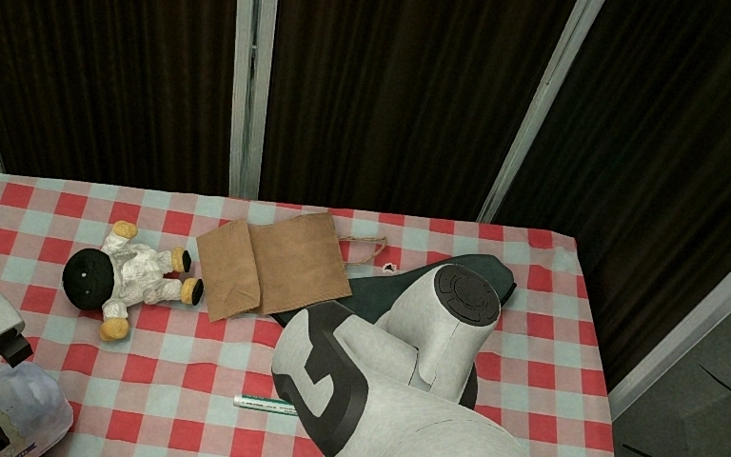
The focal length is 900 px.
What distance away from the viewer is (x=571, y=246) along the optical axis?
1459mm

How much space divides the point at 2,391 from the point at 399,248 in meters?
0.614

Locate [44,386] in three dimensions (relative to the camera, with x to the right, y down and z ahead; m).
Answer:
(-0.392, 0.192, 1.095)

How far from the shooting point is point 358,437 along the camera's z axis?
601 mm

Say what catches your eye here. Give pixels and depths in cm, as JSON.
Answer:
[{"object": "marker pen", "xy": [254, 403], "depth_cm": 107.3}, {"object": "brown paper bag", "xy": [277, 279], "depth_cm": 133.3}, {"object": "plush doll", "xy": [88, 273], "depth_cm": 121.7}]

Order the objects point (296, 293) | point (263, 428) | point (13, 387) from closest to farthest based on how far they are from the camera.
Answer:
point (13, 387) → point (263, 428) → point (296, 293)

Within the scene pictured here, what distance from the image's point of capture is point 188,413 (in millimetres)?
1211

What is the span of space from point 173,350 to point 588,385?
607 mm

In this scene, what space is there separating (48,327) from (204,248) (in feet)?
0.814

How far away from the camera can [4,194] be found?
135.2 centimetres

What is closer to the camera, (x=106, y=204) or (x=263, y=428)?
(x=263, y=428)

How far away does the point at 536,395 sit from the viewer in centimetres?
130.6

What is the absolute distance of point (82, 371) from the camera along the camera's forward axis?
1.219 m

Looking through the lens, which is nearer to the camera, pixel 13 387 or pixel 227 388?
pixel 13 387

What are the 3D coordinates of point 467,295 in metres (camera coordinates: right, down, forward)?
(0.093, 0.061, 0.812)

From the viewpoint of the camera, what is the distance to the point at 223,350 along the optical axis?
1.268 meters

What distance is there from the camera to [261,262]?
134.8 centimetres

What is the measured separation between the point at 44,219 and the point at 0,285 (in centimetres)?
12.2
